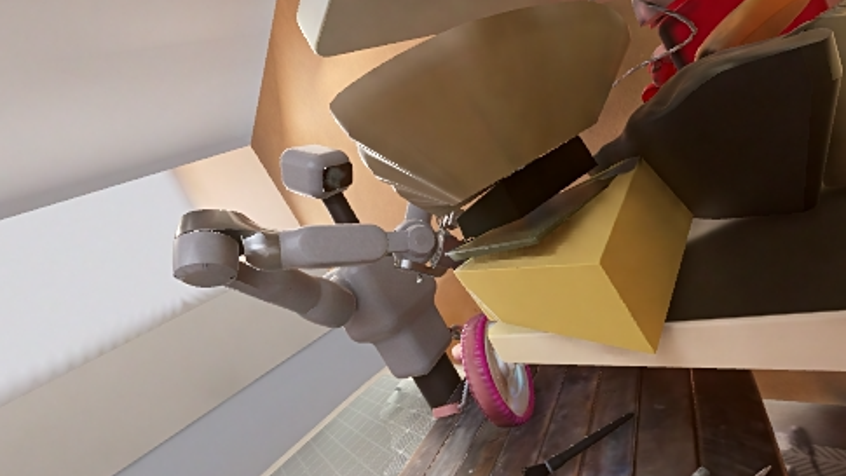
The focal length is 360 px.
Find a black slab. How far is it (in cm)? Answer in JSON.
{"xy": [506, 208], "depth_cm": 31.4}
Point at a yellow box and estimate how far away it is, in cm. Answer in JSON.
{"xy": [571, 278], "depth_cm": 21.9}
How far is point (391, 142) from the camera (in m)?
0.214
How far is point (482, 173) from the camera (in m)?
0.251
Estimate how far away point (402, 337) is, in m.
0.974
